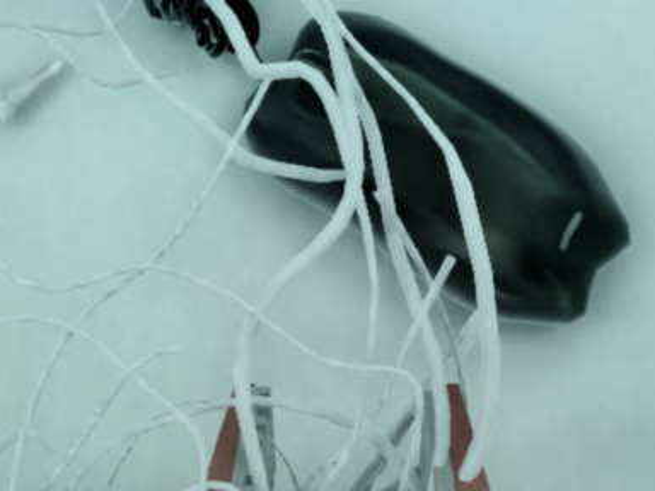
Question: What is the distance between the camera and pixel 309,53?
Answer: 20.8 centimeters.

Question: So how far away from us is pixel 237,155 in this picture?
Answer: 14.0 centimeters.

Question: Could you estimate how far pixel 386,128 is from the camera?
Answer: 19.6 centimeters.

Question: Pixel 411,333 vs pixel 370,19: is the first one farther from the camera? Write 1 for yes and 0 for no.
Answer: 0

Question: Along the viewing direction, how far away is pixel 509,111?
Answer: 19.5 centimeters.

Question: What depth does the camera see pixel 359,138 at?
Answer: 12.6 centimeters.

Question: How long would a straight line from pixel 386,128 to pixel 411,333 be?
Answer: 8.4 centimeters.

